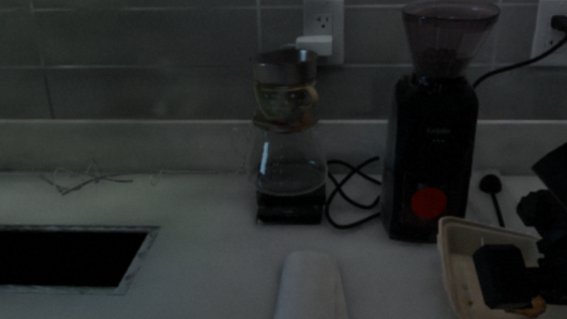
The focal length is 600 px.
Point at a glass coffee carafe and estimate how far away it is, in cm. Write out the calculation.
Position in the image: (289, 169)
Edges: (229, 141), (317, 132)
Size in the image = √((317 - 229)² + (141 - 132)²) = 88 px
Real size ≈ 15.6 cm
Distance from the camera = focal length × real size / size in the image = 600 × 15.6 / 88 = 106.4 cm
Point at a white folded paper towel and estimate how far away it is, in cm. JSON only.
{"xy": [306, 292], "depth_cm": 76.8}
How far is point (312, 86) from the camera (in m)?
0.96
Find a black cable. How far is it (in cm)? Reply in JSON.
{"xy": [326, 209], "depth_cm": 96.5}
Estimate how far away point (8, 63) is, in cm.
110.9
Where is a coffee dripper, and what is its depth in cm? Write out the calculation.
Position in the image: (288, 65)
Edges: (253, 67), (315, 67)
Size in the image = 315 - 253 = 62 px
Real size ≈ 9.8 cm
Distance from the camera = focal length × real size / size in the image = 600 × 9.8 / 62 = 94.8 cm
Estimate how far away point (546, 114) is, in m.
1.08
